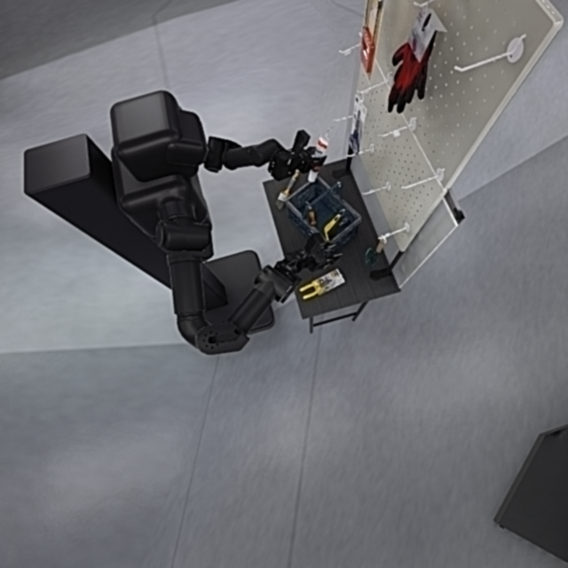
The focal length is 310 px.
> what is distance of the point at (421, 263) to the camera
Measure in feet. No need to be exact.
4 feet.
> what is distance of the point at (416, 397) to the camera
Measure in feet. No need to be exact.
7 feet.
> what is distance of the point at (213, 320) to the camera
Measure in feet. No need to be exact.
7 feet.
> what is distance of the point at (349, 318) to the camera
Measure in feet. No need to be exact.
7 feet.
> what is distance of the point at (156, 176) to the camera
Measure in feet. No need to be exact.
3 feet.
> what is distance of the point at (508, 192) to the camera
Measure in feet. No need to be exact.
8 feet.
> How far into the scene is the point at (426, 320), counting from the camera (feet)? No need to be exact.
7 feet.
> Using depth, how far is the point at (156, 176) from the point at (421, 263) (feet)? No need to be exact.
3 feet.
